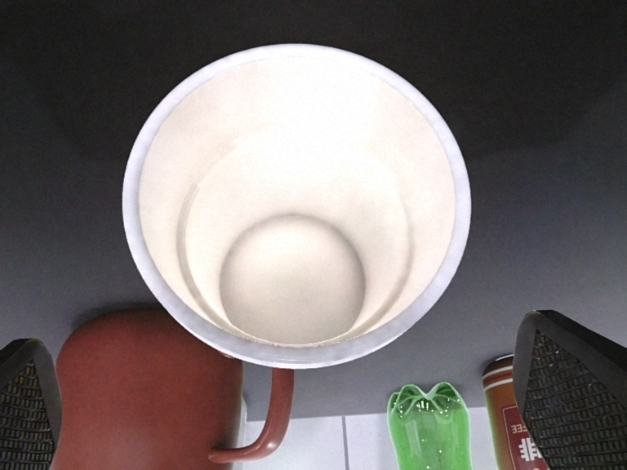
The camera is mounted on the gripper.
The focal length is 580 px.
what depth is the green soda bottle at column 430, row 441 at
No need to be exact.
approx. 17 inches

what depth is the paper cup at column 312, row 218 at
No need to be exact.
approx. 8 inches

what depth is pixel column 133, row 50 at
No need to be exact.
approx. 5 inches

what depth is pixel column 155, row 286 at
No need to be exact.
approx. 5 inches

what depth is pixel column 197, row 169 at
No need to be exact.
approx. 6 inches

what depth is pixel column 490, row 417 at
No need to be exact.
approx. 15 inches

